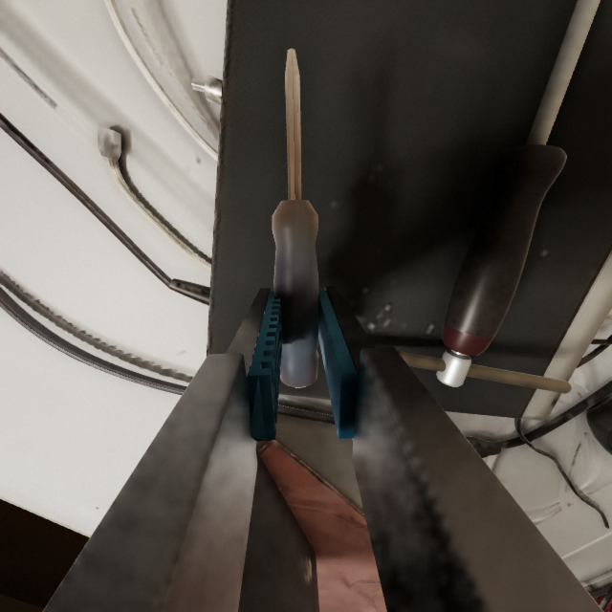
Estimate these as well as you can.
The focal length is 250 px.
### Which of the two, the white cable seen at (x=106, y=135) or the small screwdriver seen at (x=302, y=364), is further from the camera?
The white cable.

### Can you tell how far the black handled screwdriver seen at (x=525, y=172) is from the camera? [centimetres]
About 8.7 centimetres.

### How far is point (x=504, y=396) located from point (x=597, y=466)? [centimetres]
About 22.8 centimetres.

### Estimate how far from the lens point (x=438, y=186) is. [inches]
About 4.2 inches.

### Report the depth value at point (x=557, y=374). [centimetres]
About 14.1 centimetres.

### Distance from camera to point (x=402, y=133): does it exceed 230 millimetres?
No.

